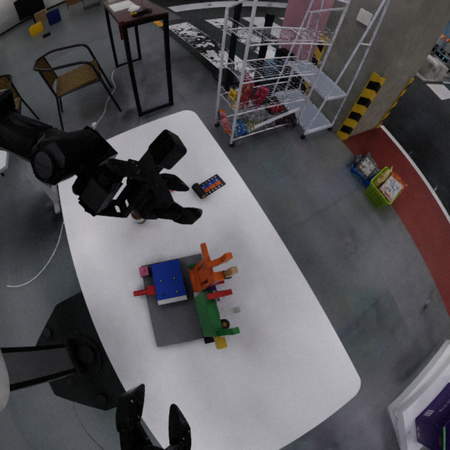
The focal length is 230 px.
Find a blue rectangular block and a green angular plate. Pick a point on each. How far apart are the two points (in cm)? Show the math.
Blue rectangular block: pixel (169, 270), depth ~ 58.9 cm
Green angular plate: pixel (210, 318), depth ~ 44.6 cm
Offset across the image ~ 13.7 cm
Depth offset = 58.9 - 44.6 = 14.3 cm
Total distance = sqrt(offset across the image**2 + depth offset**2) = sqrt(13.7**2 + 14.3**2) = 19.8 cm
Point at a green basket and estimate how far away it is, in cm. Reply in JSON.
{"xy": [385, 183], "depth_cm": 154.6}
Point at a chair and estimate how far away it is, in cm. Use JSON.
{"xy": [66, 87], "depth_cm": 143.8}
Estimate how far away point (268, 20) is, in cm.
142.8
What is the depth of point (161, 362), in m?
0.522
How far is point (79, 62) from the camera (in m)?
1.242
